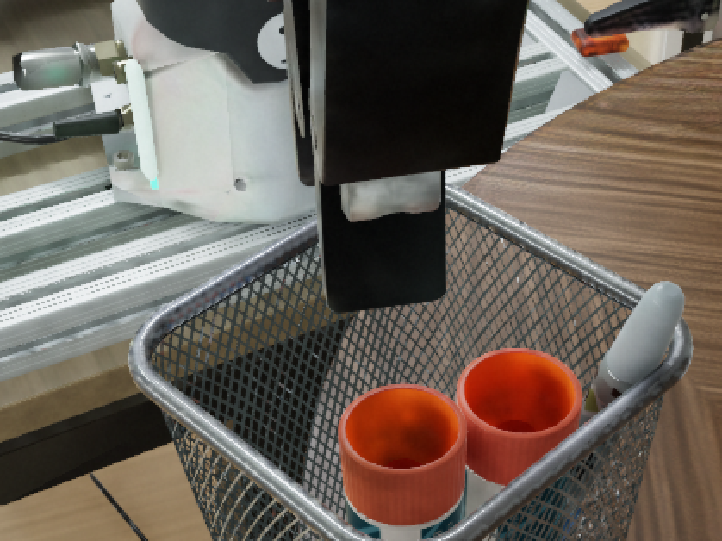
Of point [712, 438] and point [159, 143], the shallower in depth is point [712, 438].
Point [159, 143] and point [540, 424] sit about 51.1 centimetres from each other.
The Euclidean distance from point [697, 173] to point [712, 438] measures 14.6 centimetres.
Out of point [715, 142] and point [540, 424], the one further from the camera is point [715, 142].
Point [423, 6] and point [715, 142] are 41.9 centimetres apart.
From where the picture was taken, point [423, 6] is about 17.6 centimetres away.
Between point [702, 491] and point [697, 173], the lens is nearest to point [702, 491].
